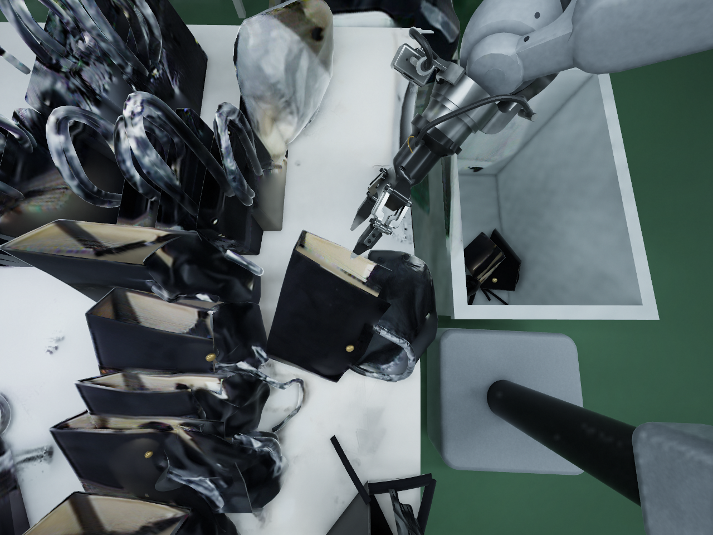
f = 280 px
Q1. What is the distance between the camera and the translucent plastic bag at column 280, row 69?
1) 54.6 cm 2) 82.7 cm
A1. 1) 54.6 cm

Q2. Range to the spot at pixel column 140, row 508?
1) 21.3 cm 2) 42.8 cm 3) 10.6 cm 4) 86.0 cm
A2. 2) 42.8 cm

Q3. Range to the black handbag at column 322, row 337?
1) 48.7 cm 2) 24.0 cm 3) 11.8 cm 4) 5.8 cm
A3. 1) 48.7 cm

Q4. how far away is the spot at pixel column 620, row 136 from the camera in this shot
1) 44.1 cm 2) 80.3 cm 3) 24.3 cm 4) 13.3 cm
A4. 2) 80.3 cm

